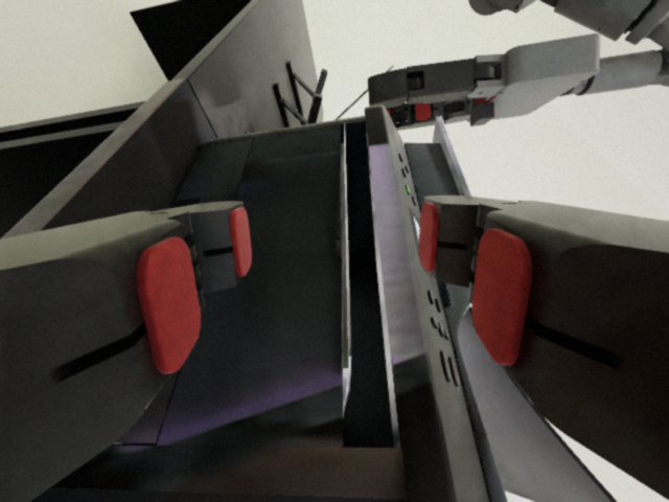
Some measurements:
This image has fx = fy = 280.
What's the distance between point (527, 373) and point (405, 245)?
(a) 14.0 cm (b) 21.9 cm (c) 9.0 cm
(a) 14.0 cm
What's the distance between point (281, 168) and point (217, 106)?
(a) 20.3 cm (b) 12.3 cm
(a) 20.3 cm
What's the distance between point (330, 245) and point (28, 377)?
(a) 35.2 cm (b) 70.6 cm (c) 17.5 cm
(c) 17.5 cm
